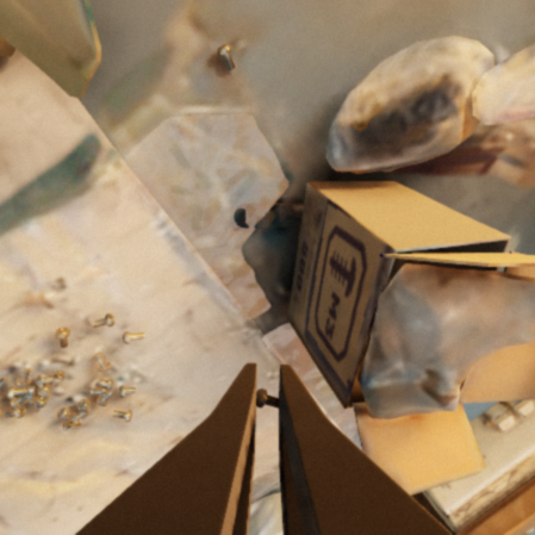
[INFO] tool tip to the small cardboard box seen at [402, 328] (centimetres): 4.3
